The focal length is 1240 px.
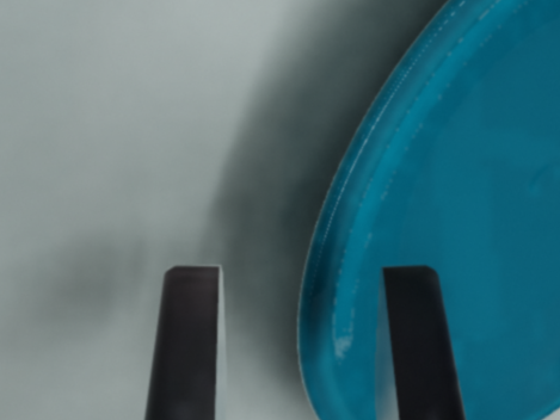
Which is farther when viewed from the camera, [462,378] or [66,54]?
[462,378]

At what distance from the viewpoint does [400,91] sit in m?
0.148

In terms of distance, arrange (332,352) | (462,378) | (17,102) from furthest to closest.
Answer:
(462,378) → (332,352) → (17,102)

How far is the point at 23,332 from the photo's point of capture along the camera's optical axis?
156mm

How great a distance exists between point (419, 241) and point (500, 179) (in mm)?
16

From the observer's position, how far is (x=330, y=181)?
0.565 feet

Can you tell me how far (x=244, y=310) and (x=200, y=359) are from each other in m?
0.044

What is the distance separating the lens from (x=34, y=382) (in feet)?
0.528

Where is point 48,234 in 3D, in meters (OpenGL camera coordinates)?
(-0.028, -0.003, -0.150)

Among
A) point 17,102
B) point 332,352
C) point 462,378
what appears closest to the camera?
point 17,102

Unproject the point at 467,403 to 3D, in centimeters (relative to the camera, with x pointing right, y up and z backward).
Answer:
(3.1, -3.2, -20.3)

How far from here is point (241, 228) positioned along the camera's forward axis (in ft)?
0.549

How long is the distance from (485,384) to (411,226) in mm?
44

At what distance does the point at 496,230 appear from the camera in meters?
0.188

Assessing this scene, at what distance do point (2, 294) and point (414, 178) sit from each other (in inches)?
2.23

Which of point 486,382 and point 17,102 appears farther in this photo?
point 486,382

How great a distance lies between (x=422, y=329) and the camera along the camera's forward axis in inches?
5.34

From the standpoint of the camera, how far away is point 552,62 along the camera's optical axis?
17.5 cm

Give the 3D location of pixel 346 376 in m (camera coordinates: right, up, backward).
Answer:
(0.009, -0.023, -0.174)

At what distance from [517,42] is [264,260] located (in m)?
0.045

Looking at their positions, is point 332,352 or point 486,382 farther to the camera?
point 486,382

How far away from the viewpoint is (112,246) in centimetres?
15.7
